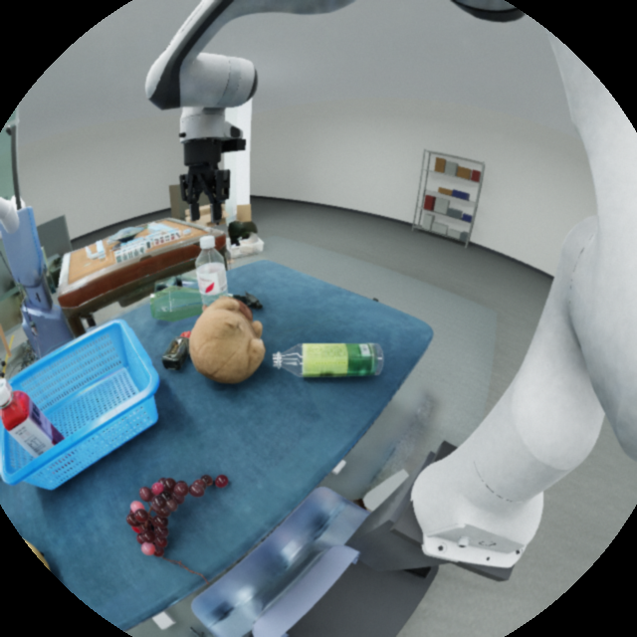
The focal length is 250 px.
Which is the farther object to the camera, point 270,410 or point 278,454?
point 270,410

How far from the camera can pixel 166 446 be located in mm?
324

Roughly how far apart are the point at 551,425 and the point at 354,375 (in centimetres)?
37.5

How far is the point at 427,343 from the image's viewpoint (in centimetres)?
59.3

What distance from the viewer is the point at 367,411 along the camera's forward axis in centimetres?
42.3

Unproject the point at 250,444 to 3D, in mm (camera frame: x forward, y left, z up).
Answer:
(354, 107, -197)

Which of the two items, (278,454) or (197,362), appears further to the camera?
(197,362)

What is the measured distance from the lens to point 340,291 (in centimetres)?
79.4

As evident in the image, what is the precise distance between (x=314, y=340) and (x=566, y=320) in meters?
0.50

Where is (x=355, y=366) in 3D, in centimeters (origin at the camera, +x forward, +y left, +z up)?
(46.1, -6.9, -8.9)

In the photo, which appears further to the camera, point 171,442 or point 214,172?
point 214,172

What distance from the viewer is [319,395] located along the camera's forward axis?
0.45 meters

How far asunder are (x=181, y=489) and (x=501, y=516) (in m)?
0.36

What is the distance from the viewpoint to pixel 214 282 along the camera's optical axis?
0.51 m

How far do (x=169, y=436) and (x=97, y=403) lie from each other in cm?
19.4

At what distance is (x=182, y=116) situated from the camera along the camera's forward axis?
1.018 ft

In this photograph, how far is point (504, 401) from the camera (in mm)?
175
